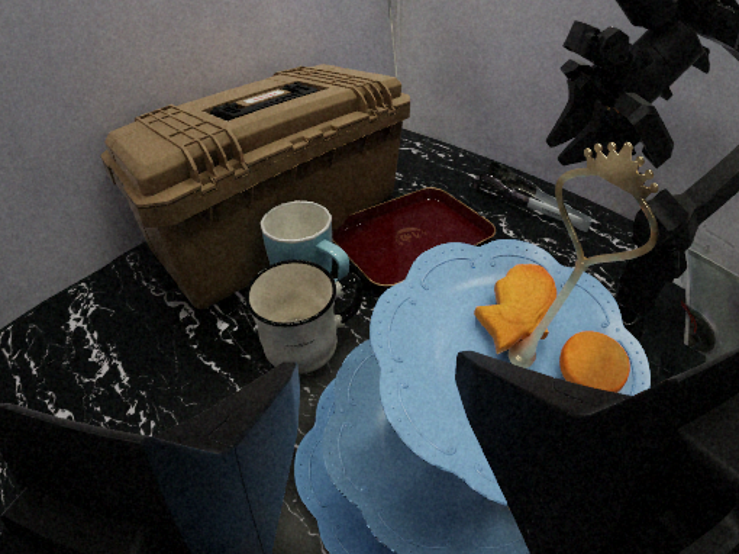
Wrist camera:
<question>Along the approach axis, how far is the white mug near (293, 315) ahead of the jaws? Reply in plain English.</question>
<answer>About 12.9 inches, forward only.</answer>
<question>how much do i slide the jaws over and up or down so they're lined up on the tan toolbox near (305, 139)
Reply in plain English.</question>
<answer>Approximately 1.9 inches to the left and 4.4 inches up.</answer>
<question>Operator question: is the white mug near (293, 315) on the right of the gripper? (yes/no)</question>
<answer>no</answer>
<question>depth of the tan toolbox near (305, 139)
Reply in plain English.</question>
<answer>17.1 inches or so.</answer>
<question>Can you tell which is nearer the fingertips, the point at (218, 396) or the point at (397, 319)? Reply in plain English.</question>
<answer>The point at (397, 319).</answer>
